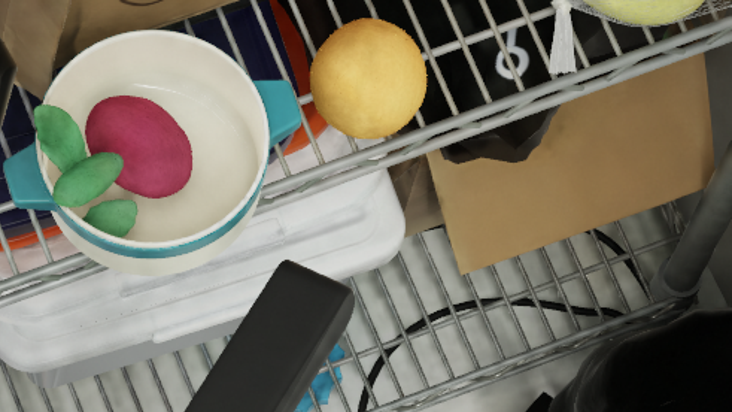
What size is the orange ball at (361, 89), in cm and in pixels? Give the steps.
Actual span ≈ 6.4 cm
Edge pixels: (336, 128), (401, 30)
Span in the image = sqrt((401 - 336)^2 + (128 - 30)^2) = 118 px
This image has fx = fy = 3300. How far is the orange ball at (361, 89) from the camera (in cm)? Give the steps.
Depth = focal length * actual span / span in the image = 3300 * 6.4 / 118 = 179.0 cm
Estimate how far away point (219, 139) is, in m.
1.82
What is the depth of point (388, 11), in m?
2.24
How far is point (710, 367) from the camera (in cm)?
220.3
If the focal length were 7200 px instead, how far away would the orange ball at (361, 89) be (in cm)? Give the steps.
Depth = focal length * actual span / span in the image = 7200 * 6.4 / 118 = 390.5 cm
